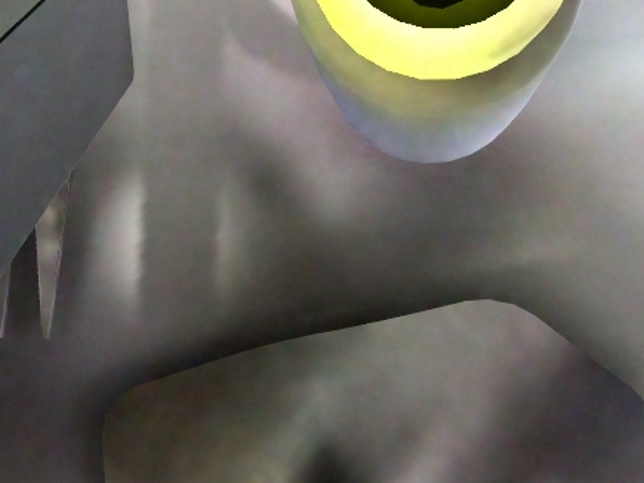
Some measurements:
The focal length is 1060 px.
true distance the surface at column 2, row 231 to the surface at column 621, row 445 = 14 centimeters
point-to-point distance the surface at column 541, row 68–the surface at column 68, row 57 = 5 centimeters
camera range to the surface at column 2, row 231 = 7 centimeters
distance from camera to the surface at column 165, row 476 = 20 centimeters
